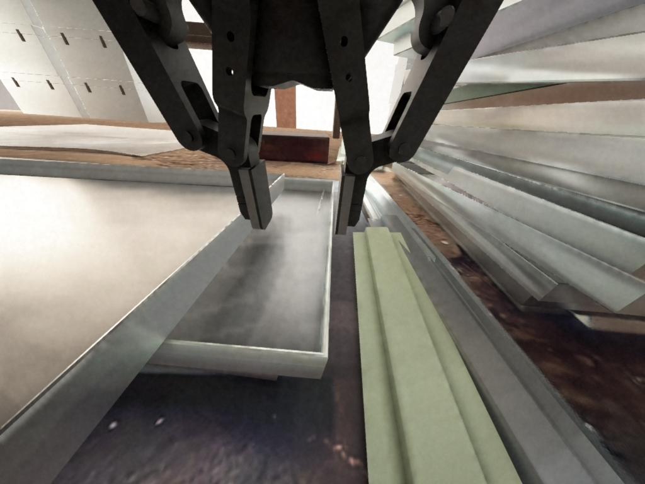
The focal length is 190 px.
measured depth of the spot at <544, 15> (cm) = 22.8
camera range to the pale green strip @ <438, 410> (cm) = 12.0
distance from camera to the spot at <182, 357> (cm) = 10.3
